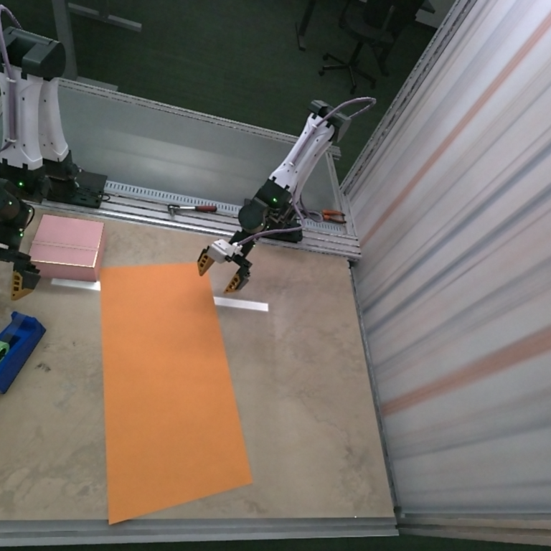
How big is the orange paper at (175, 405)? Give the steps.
Actual span ≈ 55.6 cm
Opposite edges: (168, 264), (180, 503)
Apparent span = sqrt((180 - 168)^2 + (503 - 264)^2) = 239 px
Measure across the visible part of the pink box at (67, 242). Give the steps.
Actual span ≈ 15.6 cm
Opposite edges: (62, 278), (71, 217)
Apparent span = sqrt((71 - 62)^2 + (278 - 217)^2) = 62 px
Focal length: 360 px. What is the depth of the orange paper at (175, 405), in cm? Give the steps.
Depth = focal length * actual span / apparent span = 360 * 55.6 / 239 = 83.7 cm
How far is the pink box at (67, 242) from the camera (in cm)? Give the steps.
Depth = focal length * actual span / apparent span = 360 * 15.6 / 62 = 90.6 cm
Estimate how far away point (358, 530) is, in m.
0.77
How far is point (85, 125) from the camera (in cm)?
118.2
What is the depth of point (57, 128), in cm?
82.3
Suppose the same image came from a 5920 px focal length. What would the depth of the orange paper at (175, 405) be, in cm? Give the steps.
Depth = focal length * actual span / apparent span = 5920 * 55.6 / 239 = 1377.2 cm
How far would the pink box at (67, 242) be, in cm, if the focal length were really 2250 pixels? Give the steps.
Depth = focal length * actual span / apparent span = 2250 * 15.6 / 62 = 566.1 cm
